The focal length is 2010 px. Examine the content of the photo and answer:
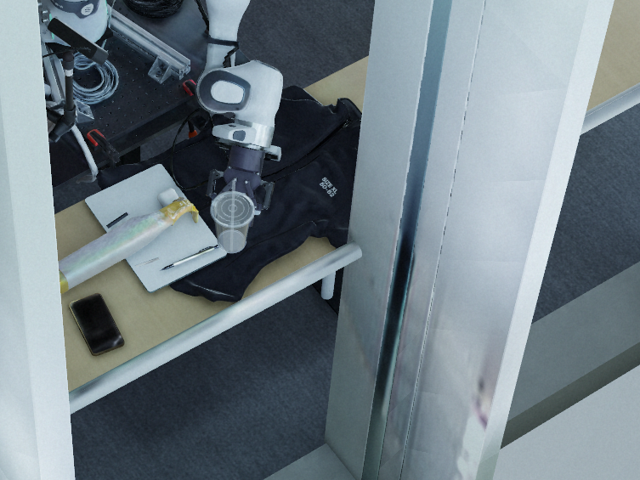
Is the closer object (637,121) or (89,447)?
(89,447)

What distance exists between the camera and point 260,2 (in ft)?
19.445

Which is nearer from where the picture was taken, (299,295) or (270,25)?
(299,295)

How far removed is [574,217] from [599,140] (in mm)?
293

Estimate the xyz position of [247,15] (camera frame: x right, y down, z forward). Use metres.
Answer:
(-0.212, -0.658, 5.891)

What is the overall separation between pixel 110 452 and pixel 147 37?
3.405ft

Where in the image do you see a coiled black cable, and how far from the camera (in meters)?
[144, 7], 4.836 meters

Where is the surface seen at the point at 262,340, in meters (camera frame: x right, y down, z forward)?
(-0.150, 0.260, 5.205)

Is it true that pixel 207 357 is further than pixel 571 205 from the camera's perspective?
No

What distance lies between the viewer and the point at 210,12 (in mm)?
4347

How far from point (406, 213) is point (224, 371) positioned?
48.60 inches

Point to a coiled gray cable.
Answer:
[99,68]

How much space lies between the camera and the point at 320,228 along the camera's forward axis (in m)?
4.517

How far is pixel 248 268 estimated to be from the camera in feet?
14.580

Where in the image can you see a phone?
(98, 341)

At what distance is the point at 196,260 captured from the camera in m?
4.460

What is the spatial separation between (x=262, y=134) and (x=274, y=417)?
101.3 centimetres

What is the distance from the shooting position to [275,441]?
5025mm

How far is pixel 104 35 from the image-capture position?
4.731m

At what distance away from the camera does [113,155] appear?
454.5 centimetres
